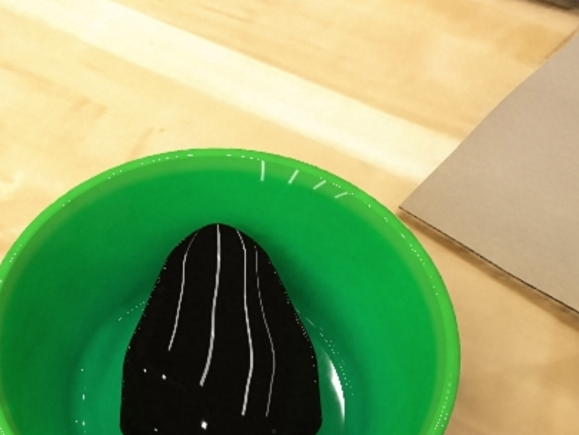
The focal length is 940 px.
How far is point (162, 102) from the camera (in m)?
0.36
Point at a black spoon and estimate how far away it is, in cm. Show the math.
Position in the image: (215, 375)
Opposite edges: (120, 406), (321, 406)
Apparent size = 321 - 120 = 201 px
Real size ≈ 5.4 cm
Distance from the camera = focal length · real size / apparent size = 940 · 5.4 / 201 = 25.3 cm
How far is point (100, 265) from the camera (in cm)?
27.6
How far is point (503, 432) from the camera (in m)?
0.28
